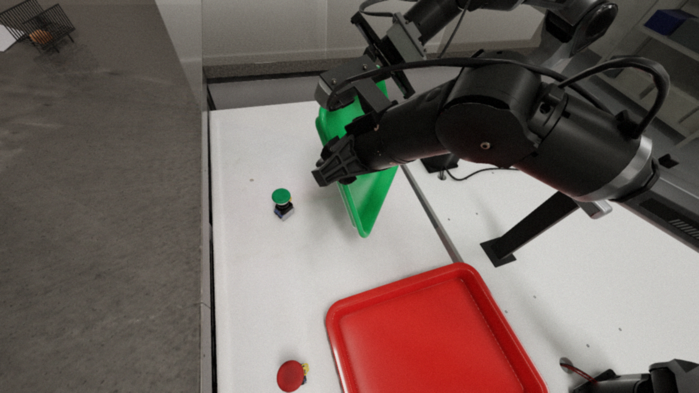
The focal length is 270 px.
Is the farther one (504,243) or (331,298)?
(504,243)

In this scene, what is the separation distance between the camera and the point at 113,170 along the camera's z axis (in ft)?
1.668

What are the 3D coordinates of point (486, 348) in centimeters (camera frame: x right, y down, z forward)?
(24.7, 27.4, 47.9)

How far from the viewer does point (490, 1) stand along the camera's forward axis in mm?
405

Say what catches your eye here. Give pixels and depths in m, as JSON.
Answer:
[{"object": "wire rack", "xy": [35, 17], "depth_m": 0.648}, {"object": "red button", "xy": [288, 382], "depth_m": 0.362}, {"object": "green button", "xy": [284, 206], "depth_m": 0.556}]

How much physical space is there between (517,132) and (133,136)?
696mm

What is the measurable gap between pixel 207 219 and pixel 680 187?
0.581m

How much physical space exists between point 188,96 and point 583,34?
0.827m

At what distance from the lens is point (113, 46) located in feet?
2.476

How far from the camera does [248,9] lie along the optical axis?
38.53 inches

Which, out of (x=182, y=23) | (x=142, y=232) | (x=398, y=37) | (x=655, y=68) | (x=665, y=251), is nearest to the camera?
(x=655, y=68)

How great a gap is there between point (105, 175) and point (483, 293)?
75.0 centimetres

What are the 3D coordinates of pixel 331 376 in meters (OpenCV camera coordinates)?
(-0.029, 0.294, 0.433)

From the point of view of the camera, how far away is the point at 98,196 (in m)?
0.473

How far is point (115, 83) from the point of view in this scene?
0.659m

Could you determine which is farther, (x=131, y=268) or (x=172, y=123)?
(x=172, y=123)

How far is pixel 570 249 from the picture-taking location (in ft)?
2.069

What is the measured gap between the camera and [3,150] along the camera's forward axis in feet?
1.674
